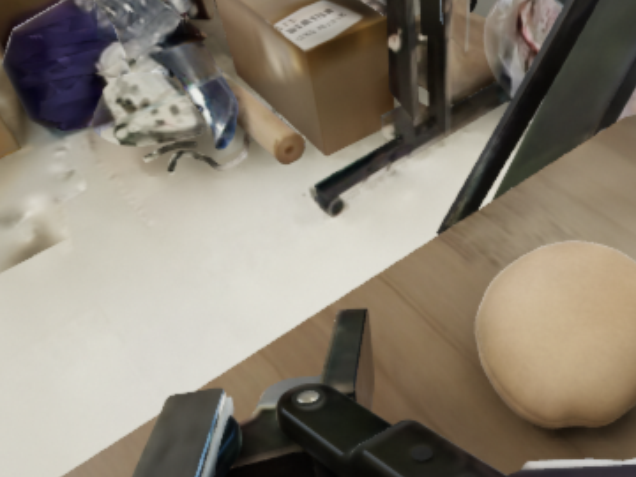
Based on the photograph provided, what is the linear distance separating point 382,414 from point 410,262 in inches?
2.34

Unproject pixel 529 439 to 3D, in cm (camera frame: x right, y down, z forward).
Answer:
(5.8, 5.5, 16.4)

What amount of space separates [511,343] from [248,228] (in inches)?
45.03

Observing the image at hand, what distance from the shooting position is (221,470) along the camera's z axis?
0.330 ft

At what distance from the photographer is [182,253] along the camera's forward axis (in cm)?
126.6

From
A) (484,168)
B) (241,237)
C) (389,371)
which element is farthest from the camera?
(241,237)

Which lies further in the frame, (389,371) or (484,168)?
(484,168)

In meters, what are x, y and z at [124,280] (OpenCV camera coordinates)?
(-0.350, 0.081, 1.240)

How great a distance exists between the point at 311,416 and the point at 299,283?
3.480ft

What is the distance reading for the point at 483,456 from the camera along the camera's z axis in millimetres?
163

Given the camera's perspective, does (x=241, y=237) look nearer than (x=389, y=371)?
No

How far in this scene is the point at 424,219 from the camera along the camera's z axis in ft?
4.035

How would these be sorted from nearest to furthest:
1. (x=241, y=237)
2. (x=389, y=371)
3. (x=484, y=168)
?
(x=389, y=371) → (x=484, y=168) → (x=241, y=237)

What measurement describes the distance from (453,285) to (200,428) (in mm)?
123

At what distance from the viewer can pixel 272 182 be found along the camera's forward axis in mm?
1375

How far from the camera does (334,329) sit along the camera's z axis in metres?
0.143

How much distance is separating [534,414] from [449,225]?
9.0cm

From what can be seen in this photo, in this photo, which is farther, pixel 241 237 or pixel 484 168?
pixel 241 237

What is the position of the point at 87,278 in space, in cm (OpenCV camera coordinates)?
(-42.0, 7.9, 125.8)

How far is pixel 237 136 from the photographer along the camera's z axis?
1.507 metres

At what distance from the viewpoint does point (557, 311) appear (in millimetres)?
156

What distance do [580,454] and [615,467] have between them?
0.079m

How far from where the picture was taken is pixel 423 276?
21.1 cm
